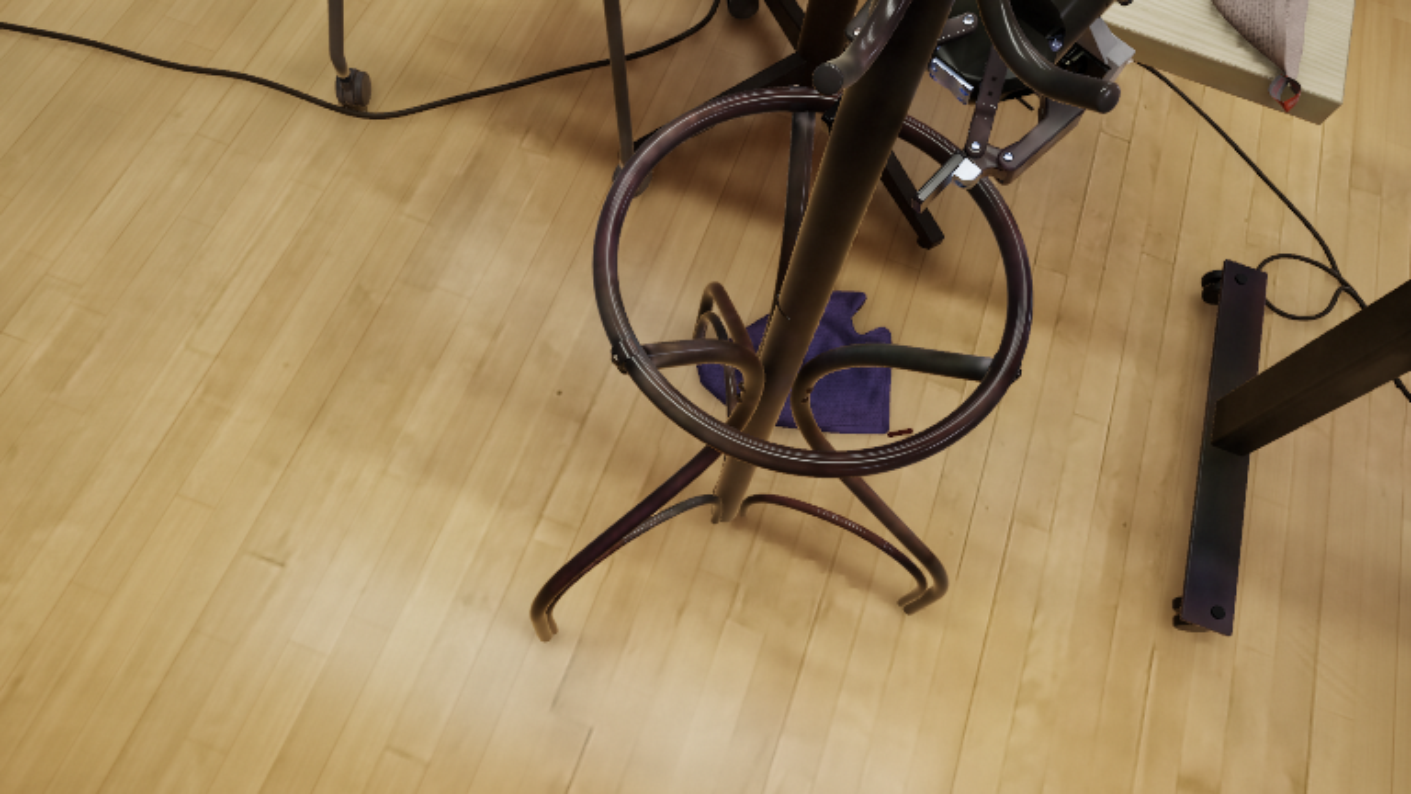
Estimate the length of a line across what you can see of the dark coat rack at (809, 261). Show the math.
True size ≈ 30.3 cm
Opposite edges: (595, 294), (1019, 368)
Size in the image = √((1019 − 595)² + (368 − 294)²) = 430 px
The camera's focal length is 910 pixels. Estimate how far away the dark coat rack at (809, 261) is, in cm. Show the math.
Distance from the camera = focal length × true size / size in the image = 910 × 30.3 / 430 = 64.1 cm
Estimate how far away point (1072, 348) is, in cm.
145.8
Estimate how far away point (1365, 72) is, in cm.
176.0
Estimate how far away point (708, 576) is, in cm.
126.1
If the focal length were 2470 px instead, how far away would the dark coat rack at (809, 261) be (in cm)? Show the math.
Distance from the camera = focal length × true size / size in the image = 2470 × 30.3 / 430 = 174.0 cm
